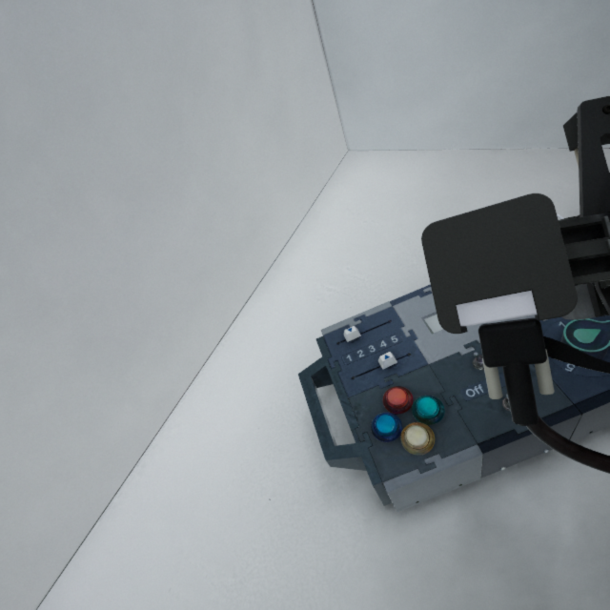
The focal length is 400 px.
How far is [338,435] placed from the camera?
20.79 inches

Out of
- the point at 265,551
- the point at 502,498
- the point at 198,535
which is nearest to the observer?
the point at 502,498

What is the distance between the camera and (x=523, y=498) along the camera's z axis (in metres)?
0.422

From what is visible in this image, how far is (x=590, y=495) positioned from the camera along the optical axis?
0.408 meters

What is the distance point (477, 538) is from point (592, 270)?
36.8 cm

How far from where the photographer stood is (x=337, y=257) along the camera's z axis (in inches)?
29.64

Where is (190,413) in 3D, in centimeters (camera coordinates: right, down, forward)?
(-17.9, 16.8, 62.3)

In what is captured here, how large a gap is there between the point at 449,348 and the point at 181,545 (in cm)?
40.7

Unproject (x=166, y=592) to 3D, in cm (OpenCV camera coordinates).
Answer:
(-16.2, 33.6, 46.7)

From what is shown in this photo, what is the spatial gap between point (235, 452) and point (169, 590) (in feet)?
0.553

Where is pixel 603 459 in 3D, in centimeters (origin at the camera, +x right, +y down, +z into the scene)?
(11.1, 5.7, 14.8)

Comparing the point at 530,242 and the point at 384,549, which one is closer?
the point at 530,242

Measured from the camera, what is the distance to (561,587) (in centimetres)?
37.0

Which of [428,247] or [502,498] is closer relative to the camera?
[428,247]

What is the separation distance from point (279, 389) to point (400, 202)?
1.484ft

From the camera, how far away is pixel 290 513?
0.483m

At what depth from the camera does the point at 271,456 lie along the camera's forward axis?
53.7 centimetres

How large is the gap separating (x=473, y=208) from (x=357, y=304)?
0.289 meters

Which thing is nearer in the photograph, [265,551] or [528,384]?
[528,384]

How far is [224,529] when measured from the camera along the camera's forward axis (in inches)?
19.43

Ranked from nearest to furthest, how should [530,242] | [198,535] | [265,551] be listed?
[530,242] < [265,551] < [198,535]

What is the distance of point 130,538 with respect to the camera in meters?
0.522

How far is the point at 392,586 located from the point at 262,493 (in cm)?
18.1
